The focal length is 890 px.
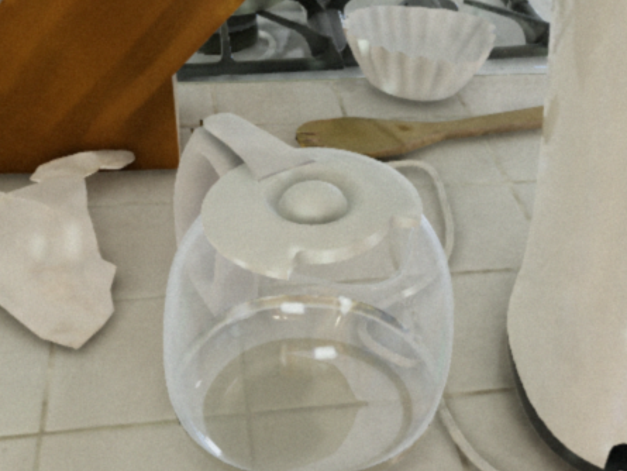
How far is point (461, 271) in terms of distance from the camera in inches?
23.99

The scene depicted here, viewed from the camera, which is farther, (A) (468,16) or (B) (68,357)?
(A) (468,16)

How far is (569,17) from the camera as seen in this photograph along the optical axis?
0.38 m

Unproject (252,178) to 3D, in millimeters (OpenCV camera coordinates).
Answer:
(-29, -27, 432)

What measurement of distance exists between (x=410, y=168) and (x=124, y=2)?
0.25m

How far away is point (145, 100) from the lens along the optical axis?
0.67 metres

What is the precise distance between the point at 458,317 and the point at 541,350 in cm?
10.4

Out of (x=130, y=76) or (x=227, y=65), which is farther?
(x=227, y=65)

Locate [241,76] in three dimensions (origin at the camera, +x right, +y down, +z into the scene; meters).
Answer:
(-0.069, -0.153, 0.882)

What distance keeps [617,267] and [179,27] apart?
1.224 feet

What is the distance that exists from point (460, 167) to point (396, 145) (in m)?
0.05

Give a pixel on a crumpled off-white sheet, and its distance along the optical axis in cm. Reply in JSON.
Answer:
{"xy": [61, 292], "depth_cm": 56.1}

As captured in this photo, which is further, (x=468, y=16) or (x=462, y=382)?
(x=468, y=16)

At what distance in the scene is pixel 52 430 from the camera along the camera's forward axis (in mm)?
486

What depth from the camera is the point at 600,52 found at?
36.3 cm

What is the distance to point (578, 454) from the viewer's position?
450 millimetres

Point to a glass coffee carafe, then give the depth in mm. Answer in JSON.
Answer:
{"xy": [303, 313], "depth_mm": 381}

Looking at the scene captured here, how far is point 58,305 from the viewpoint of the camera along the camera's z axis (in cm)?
55.4

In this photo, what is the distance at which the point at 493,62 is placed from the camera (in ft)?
2.98
